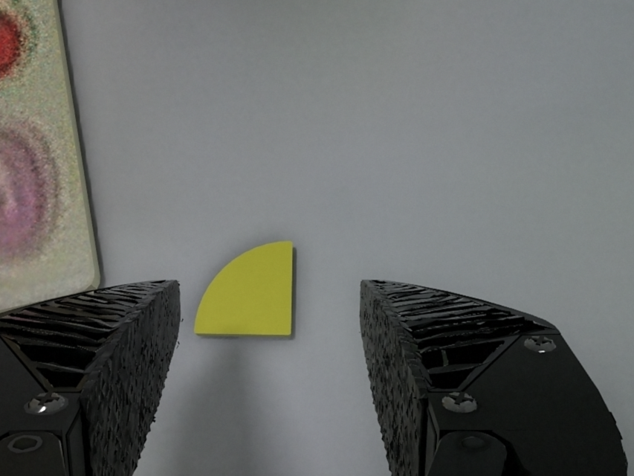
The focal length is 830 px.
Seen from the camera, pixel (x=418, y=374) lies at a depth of 12 centimeters.
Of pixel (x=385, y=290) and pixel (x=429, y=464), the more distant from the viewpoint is pixel (x=385, y=290).
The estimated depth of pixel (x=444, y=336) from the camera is 13 centimeters.
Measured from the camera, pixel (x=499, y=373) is 12 centimeters away.
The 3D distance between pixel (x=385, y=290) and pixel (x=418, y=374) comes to 5 centimeters.
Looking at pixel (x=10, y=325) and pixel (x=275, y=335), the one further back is pixel (x=275, y=335).
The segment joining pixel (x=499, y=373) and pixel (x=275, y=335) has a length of 11 centimeters.
